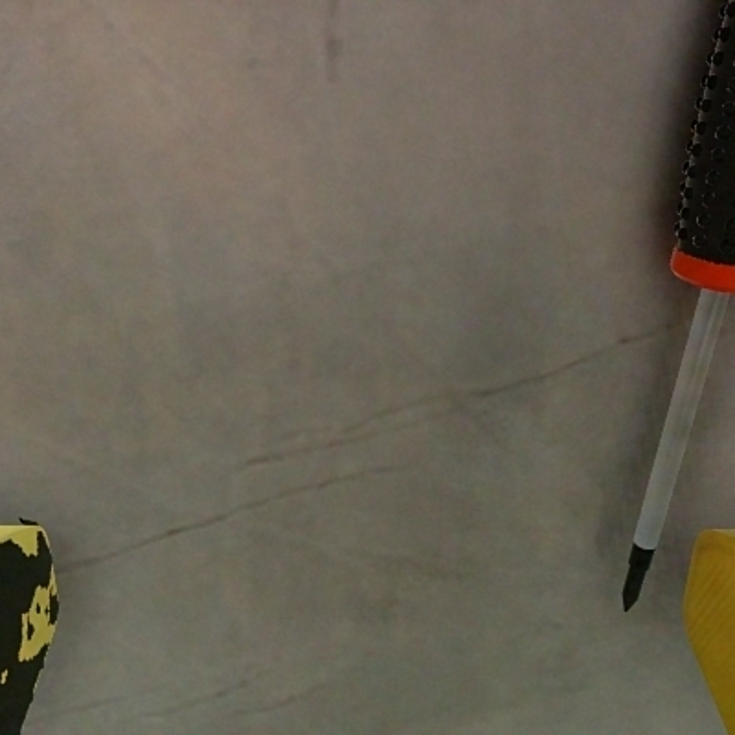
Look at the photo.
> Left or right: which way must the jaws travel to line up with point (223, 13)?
Left.
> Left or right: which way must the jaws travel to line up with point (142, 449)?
Left.
